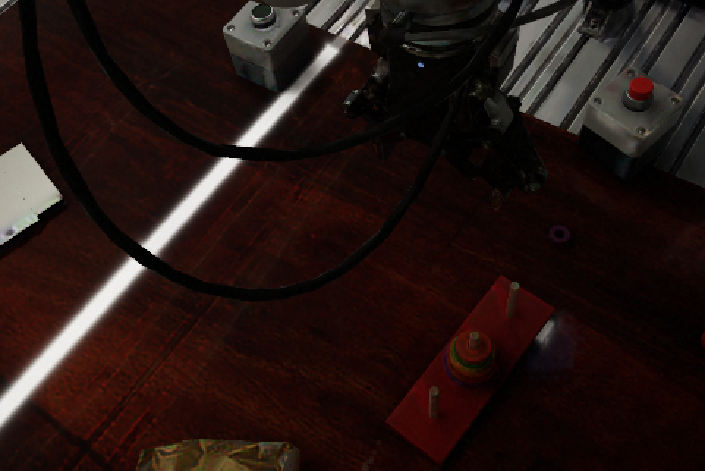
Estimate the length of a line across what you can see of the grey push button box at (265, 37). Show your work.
True size: about 9.8 cm
Edge pixels: (237, 13), (301, 69)
Size in pixels = sqrt((301 - 237)^2 + (69 - 13)^2) = 85 px
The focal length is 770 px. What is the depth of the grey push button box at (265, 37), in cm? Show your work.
Distance = focal length * true size / size in pixels = 770 * 9.8 / 85 = 88.8 cm
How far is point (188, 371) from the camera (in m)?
0.733
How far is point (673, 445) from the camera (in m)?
0.653
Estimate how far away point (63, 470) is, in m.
0.695
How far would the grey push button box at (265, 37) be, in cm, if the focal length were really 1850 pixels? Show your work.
Distance = focal length * true size / size in pixels = 1850 * 9.8 / 85 = 213.3 cm
